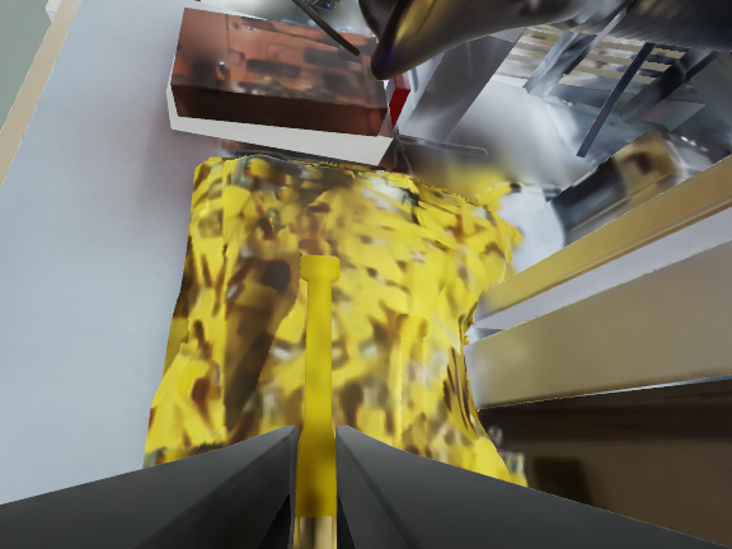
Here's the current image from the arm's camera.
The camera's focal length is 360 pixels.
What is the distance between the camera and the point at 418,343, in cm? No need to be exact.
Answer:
14
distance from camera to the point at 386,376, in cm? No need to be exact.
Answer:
13
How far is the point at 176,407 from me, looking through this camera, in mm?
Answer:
111
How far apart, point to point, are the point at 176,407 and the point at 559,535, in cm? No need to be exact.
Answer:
12
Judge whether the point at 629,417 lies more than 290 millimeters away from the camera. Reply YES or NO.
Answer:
NO
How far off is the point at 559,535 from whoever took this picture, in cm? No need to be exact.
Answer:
2
